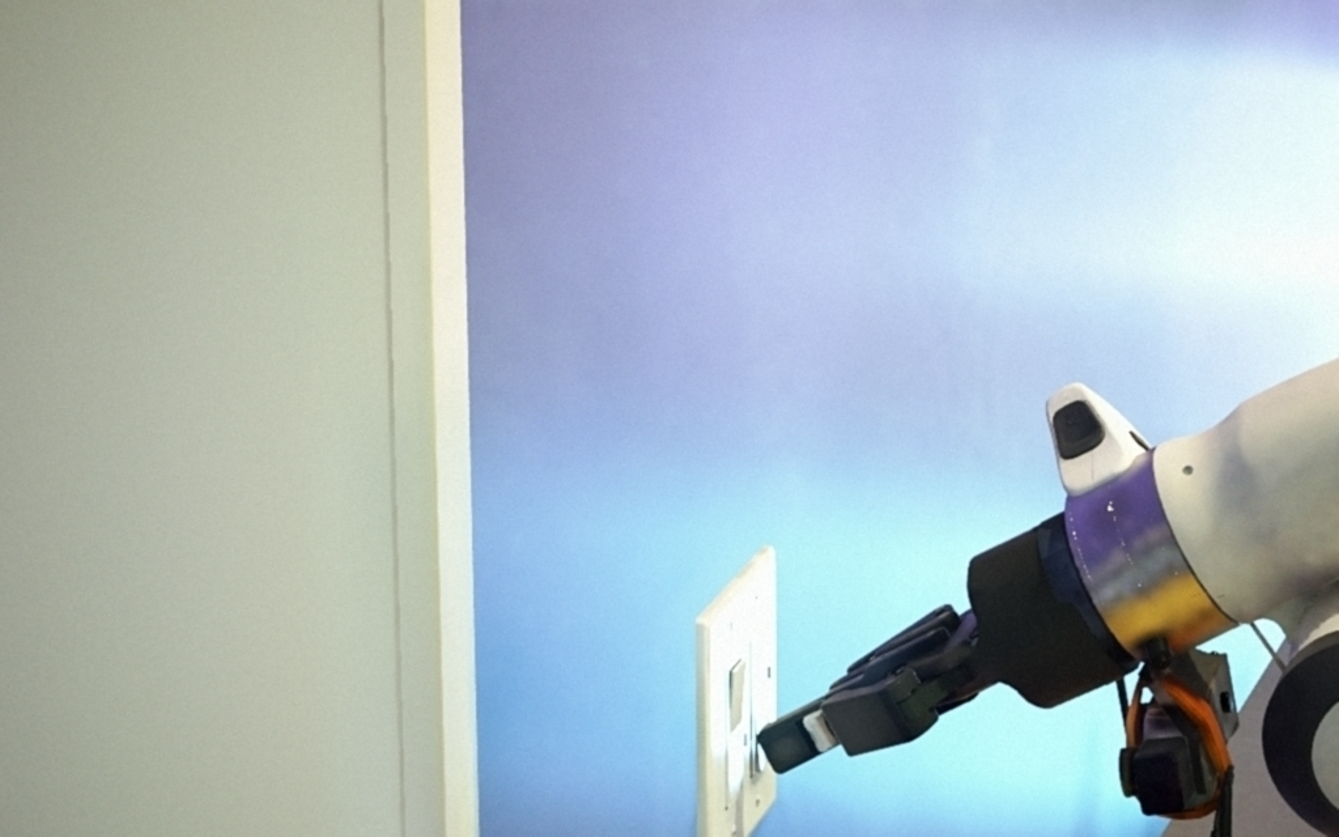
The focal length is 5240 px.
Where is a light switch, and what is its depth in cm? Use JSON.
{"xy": [734, 752], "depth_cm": 236.3}
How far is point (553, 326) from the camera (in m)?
2.070
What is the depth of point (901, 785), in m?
2.752
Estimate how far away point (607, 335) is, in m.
2.147
